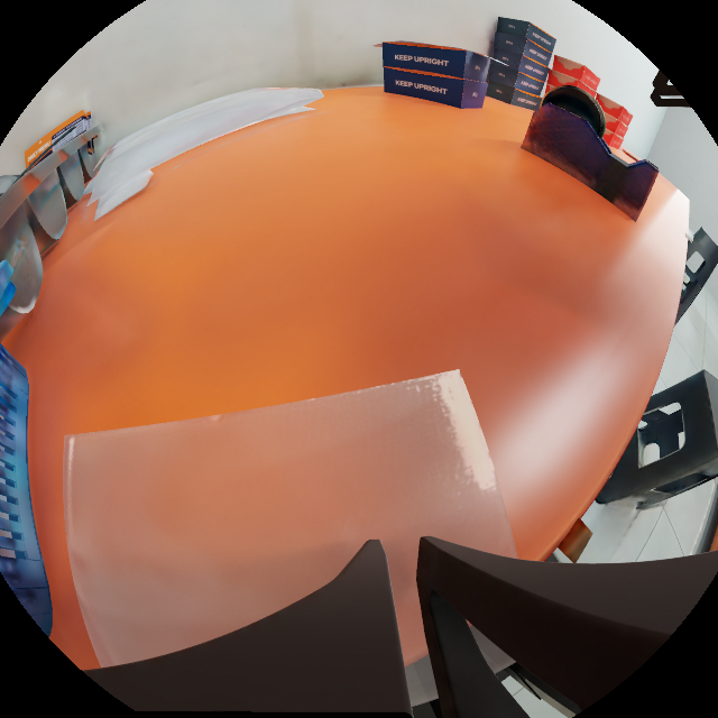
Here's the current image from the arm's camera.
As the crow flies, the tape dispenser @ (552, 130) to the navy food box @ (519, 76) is sixty-six centimetres.
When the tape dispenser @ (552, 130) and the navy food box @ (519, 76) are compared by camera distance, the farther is the navy food box.
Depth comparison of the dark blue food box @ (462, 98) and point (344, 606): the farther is the dark blue food box @ (462, 98).
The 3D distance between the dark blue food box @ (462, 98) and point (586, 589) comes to fifty-eight centimetres.
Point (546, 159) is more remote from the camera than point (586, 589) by twenty-one centimetres.
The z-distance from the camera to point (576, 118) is sixteen centimetres.
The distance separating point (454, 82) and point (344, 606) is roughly fifty-nine centimetres.
